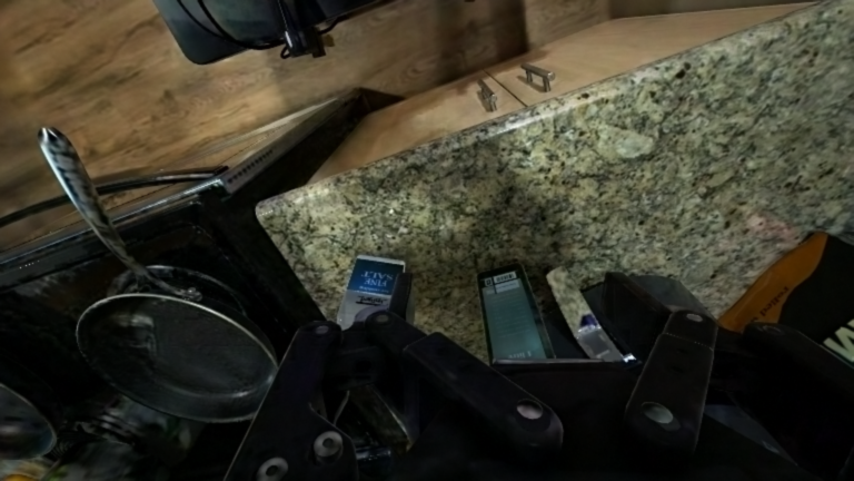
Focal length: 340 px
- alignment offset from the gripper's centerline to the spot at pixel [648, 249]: Right by 26.9 cm, down by 9.8 cm.
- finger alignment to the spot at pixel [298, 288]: Left by 24.8 cm, down by 17.2 cm.
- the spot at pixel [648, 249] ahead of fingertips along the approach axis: 30.7 cm.
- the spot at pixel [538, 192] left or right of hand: Right.
